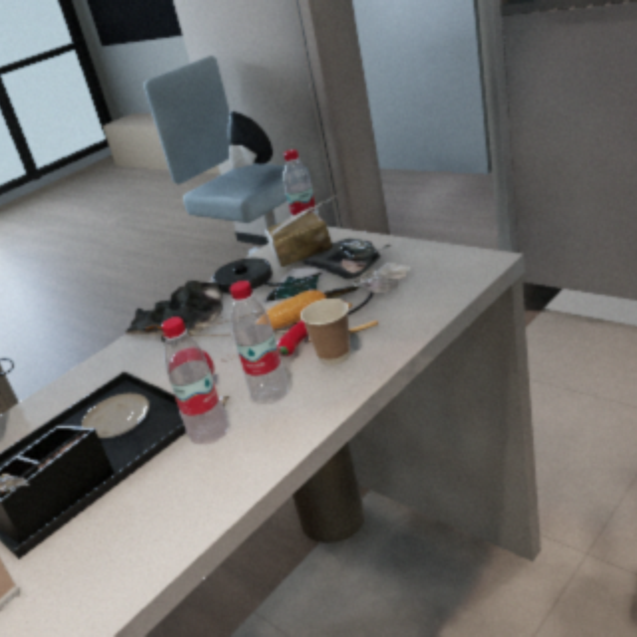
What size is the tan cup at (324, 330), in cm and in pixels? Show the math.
Physical size ≈ 11.1 cm
Opposite edges: (323, 299), (327, 364)
Size in the image = √((327 - 323)² + (364 - 299)²) = 65 px
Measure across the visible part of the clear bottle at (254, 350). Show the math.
Physical size ≈ 6.0 cm
Opposite edges: (239, 355), (276, 344)
Size in the image = √((276 - 239)² + (355 - 344)²) = 39 px
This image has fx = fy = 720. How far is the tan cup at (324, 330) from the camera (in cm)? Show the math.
Distance = focal length × physical size / size in the image = 720 × 11.1 / 65 = 123.0 cm
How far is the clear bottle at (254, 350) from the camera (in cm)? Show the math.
Distance = focal length × physical size / size in the image = 720 × 6.0 / 39 = 110.8 cm
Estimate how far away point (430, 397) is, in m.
1.69
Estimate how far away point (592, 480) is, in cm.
191.0
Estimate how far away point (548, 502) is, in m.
1.88
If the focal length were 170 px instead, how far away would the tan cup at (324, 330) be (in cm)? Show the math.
Distance = focal length × physical size / size in the image = 170 × 11.1 / 65 = 29.0 cm
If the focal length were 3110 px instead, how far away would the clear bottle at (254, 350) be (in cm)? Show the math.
Distance = focal length × physical size / size in the image = 3110 × 6.0 / 39 = 478.5 cm
